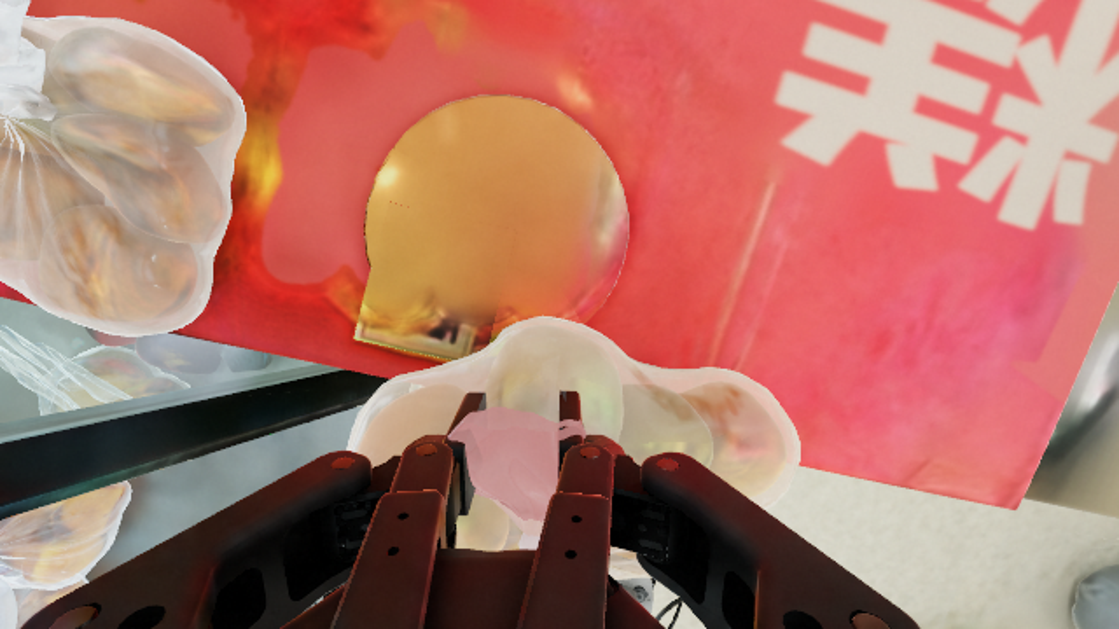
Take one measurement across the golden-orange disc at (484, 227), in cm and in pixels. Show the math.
Actual size ≈ 16.0 cm
Endpoints: (365, 218), (629, 238)
Size in pixels = sqrt((629 - 365)^2 + (238 - 218)^2) = 265 px
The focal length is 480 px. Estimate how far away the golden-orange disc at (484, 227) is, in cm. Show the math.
Distance = focal length * actual size / size in pixels = 480 * 16.0 / 265 = 29.0 cm
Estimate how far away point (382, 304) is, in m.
0.30
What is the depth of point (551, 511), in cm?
9.2
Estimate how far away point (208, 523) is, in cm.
9.3
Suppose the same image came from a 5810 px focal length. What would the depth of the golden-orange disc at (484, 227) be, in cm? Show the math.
Distance = focal length * actual size / size in pixels = 5810 * 16.0 / 265 = 350.8 cm
